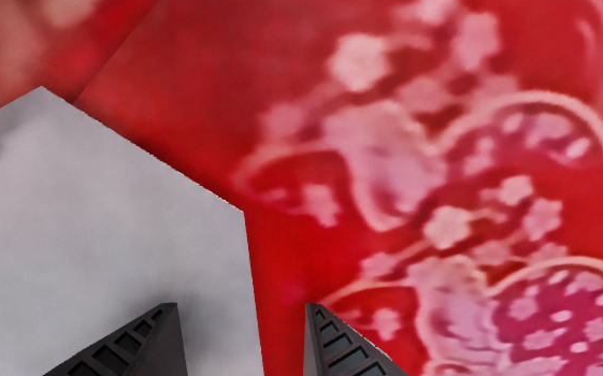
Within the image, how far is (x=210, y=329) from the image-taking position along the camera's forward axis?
77mm

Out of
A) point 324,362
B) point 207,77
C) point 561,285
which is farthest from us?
point 561,285

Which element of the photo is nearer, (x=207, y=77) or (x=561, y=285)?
(x=207, y=77)

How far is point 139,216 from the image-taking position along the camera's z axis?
68mm

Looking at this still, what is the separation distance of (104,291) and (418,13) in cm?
11.7

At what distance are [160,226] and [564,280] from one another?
0.13 meters

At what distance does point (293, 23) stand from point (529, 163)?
3.09 inches

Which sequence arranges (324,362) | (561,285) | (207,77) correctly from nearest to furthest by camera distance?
(324,362) → (207,77) → (561,285)

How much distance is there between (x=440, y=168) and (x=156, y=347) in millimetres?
90

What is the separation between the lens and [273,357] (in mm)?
95

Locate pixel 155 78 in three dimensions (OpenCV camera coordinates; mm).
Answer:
(-41, -29, 72)

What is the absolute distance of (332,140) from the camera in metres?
0.08

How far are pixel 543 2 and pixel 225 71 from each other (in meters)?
0.08

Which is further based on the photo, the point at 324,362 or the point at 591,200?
the point at 591,200

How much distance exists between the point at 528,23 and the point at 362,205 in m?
0.06

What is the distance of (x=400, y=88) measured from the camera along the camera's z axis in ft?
0.26

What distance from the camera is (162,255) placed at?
71mm

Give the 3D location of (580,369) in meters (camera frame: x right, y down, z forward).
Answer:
(0.107, 0.071, 0.106)

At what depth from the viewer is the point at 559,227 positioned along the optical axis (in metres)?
0.09

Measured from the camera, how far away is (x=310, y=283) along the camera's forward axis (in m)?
0.09

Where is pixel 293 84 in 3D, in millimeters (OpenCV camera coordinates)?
(-3, -28, 76)

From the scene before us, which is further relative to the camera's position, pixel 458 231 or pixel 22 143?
pixel 458 231

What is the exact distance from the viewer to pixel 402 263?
0.293ft
